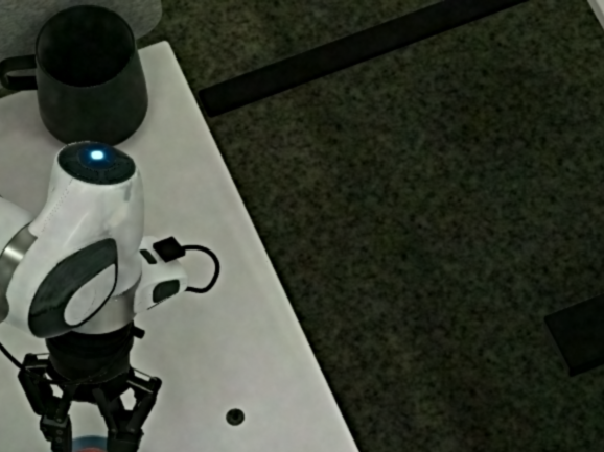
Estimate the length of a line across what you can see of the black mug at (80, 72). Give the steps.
Real size ≈ 15.5 cm
Endpoints: (41, 28), (134, 133)
Apparent size = √((134 - 41)² + (133 - 28)²) = 140 px
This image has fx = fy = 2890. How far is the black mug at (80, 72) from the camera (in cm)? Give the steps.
Depth = focal length · real size / apparent size = 2890 · 15.5 / 140 = 320.0 cm
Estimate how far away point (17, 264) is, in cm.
249.9
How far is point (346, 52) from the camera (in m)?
3.880
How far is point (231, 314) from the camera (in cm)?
306.1
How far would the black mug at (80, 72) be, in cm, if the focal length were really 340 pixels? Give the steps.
Depth = focal length · real size / apparent size = 340 · 15.5 / 140 = 37.6 cm
